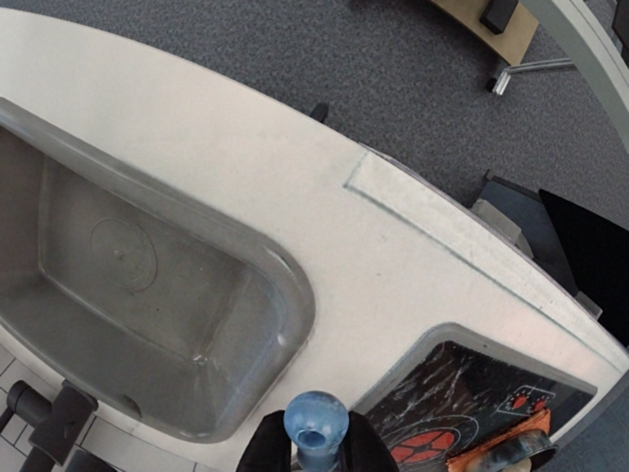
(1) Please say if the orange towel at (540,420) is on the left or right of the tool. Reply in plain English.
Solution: That's right.
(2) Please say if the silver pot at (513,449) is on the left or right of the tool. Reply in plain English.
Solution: That's right.
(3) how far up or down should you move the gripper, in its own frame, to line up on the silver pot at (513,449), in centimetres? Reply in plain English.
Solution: Move 9.6cm down.
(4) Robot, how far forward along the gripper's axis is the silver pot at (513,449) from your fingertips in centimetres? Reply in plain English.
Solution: 4.1cm along the approach axis.
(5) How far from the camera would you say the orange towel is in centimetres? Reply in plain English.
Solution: The depth is 16.6cm.
